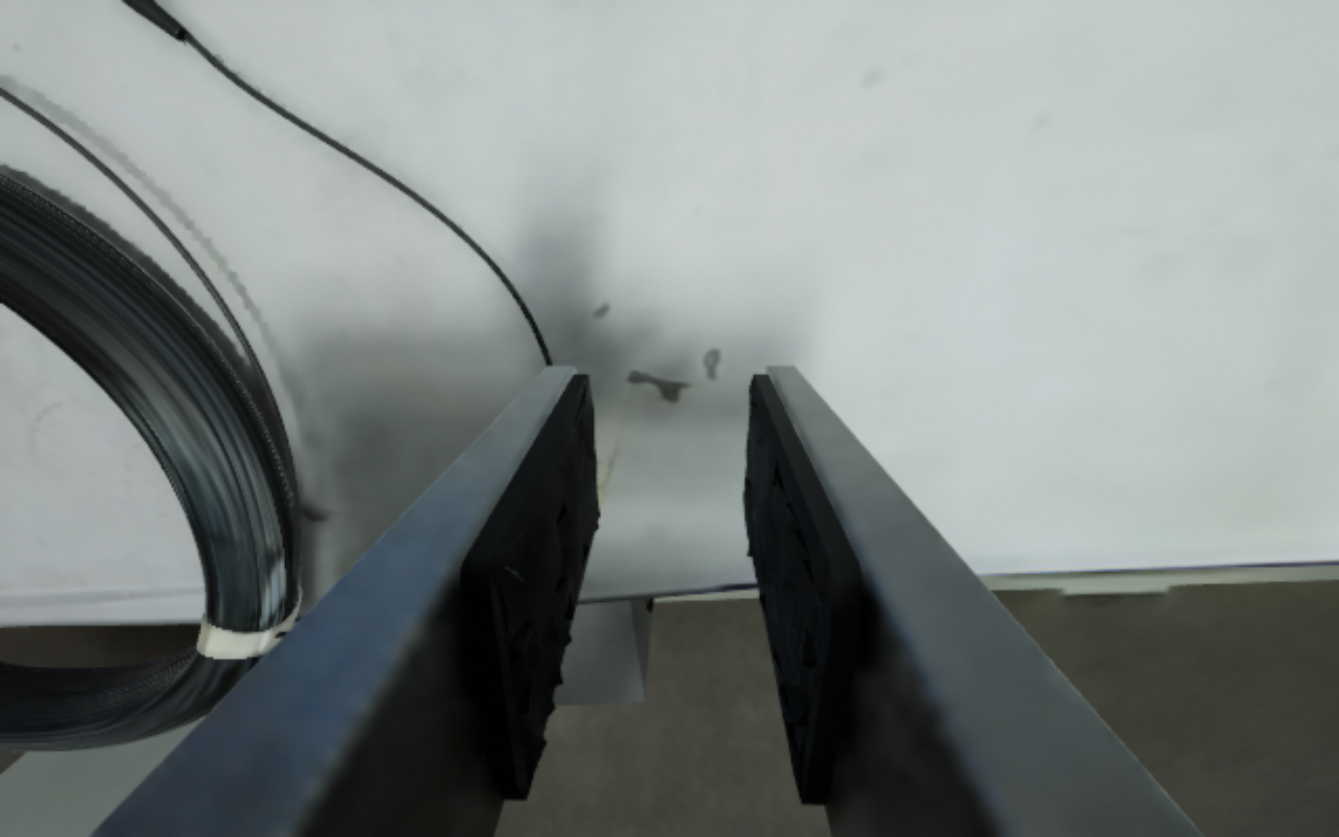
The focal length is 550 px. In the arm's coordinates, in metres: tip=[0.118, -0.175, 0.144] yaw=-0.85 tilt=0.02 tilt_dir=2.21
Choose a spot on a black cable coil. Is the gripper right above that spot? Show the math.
Black cable coil: pixel (237, 511)
Going straight down, the gripper lands at: (685, 295)
Offset right in the image ≈ -0.168 m
Offset up in the image ≈ -0.076 m
Image right, in the arm's axes = (cos(yaw), sin(yaw)) = (cos(-0.85), sin(-0.85)) = (0.660, -0.751)
Image up, in the arm's axes = (-sin(yaw), cos(yaw)) = (0.751, 0.660)
Move = offset right × image right + offset up × image up = -0.168 × (0.660, -0.751) + (-0.076) × (0.751, 0.660) = (-0.168, 0.076) m
Target = tip + move = (0.118, -0.175) + (-0.168, 0.076) = (-0.050, -0.099) m
Length of the move = √((-0.168)² + 0.076²) = 0.184 m
Lined up (within 0.02 m)? 0.184 ≥ 0.02, so no
